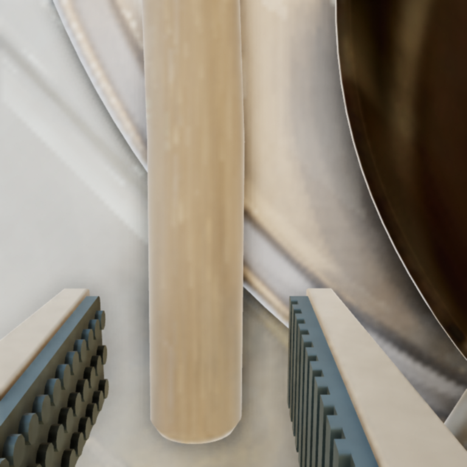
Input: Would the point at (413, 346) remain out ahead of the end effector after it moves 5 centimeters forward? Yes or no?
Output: No
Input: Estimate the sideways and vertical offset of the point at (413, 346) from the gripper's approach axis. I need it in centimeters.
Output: 4.5 to the right, 1.1 down
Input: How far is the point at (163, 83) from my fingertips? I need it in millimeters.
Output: 45
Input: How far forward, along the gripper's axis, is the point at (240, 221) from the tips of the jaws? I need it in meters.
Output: 0.011
